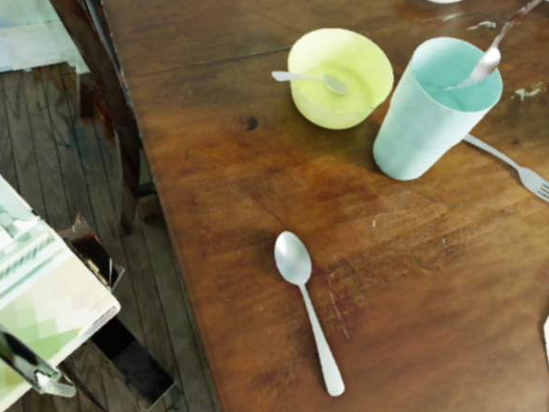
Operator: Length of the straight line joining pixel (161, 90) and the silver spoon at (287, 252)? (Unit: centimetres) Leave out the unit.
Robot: 24.0
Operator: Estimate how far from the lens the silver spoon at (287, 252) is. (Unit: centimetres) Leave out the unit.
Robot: 46.7
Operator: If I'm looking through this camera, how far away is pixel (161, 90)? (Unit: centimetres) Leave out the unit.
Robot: 53.7
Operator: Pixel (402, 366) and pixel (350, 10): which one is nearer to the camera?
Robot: pixel (402, 366)
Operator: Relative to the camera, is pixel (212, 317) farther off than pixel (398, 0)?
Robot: No
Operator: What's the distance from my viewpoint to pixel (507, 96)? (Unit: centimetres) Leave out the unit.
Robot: 60.1
